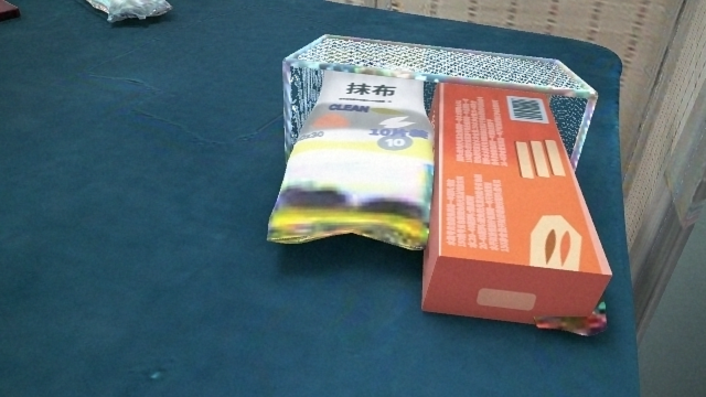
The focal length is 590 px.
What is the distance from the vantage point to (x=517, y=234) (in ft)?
1.04

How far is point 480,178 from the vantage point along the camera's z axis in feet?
1.18

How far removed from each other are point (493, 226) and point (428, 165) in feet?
0.23

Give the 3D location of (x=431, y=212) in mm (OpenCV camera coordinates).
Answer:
(48, 8, 358)

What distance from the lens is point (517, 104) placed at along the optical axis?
443 millimetres

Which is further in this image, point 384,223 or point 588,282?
point 384,223

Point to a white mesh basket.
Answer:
(288, 61)

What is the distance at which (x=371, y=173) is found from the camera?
368 millimetres

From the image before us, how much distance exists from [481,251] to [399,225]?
61mm

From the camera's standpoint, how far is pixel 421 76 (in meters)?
0.38

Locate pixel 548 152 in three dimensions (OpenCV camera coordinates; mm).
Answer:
(128, -30, 387)

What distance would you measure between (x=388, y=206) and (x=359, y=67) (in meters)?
0.10

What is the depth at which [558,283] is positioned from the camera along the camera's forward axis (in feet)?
0.99

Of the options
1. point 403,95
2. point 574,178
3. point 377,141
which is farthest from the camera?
point 403,95

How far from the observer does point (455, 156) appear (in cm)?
37.9

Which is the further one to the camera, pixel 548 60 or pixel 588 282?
pixel 548 60

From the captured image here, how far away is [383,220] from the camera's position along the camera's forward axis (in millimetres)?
351

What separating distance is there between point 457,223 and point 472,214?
0.01 m
